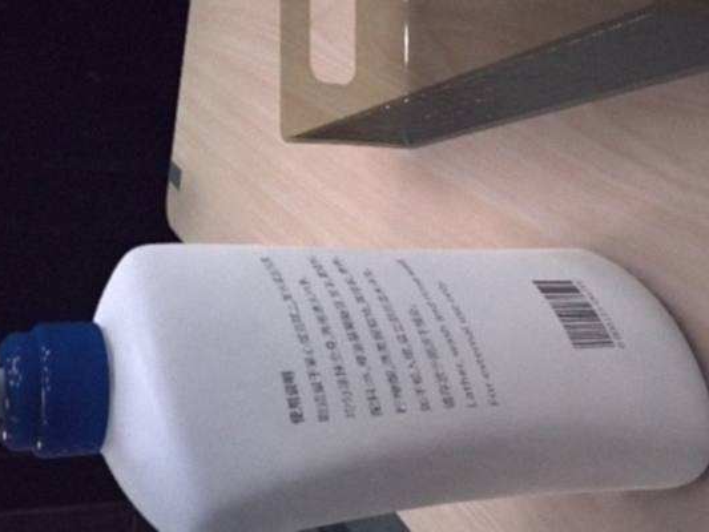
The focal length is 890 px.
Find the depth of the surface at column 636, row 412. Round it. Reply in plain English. The distance between the lens and the surface at column 636, row 412 is 0.29 m.
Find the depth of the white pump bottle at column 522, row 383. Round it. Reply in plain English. The distance between the lens and the white pump bottle at column 522, row 383 is 0.27 m.
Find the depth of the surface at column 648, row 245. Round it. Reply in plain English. The distance between the lens and the surface at column 648, row 245 is 0.34 m.
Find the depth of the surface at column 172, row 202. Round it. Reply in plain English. The distance between the lens and the surface at column 172, row 202 is 0.90 m.
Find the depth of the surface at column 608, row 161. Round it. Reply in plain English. The distance between the lens and the surface at column 608, row 161 is 0.36 m.
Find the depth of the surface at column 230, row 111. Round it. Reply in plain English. The distance between the lens and the surface at column 230, row 111 is 0.75 m.
